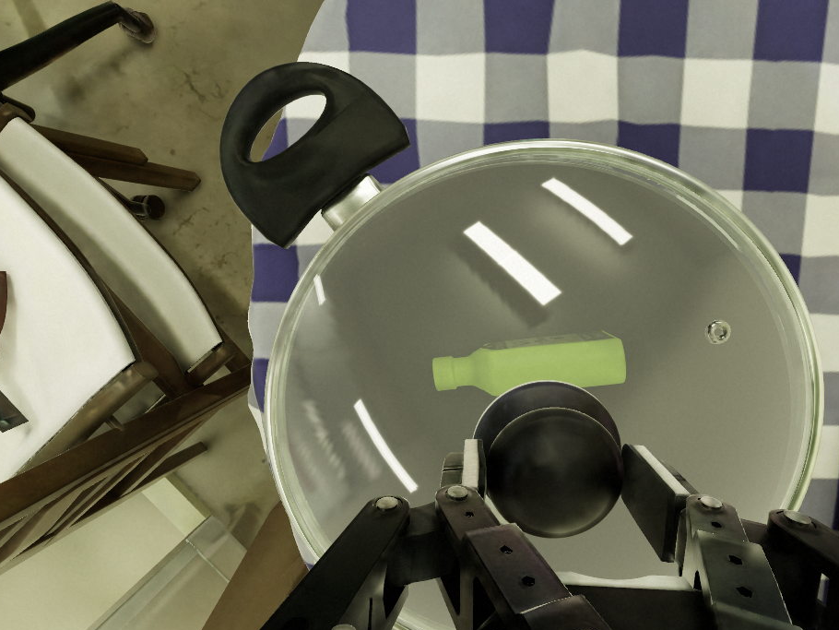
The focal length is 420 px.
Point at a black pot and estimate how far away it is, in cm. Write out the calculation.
Position in the image: (369, 131)
Opposite edges: (236, 204), (370, 87)
Size in pixels = √((370 − 236)² + (204 − 87)²) = 178 px
Actual size ≈ 7.7 cm
Distance = focal length × actual size / size in pixels = 420 × 7.7 / 178 = 18.2 cm
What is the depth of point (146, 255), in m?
0.623
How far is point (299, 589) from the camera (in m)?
0.079
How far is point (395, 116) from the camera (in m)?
0.183
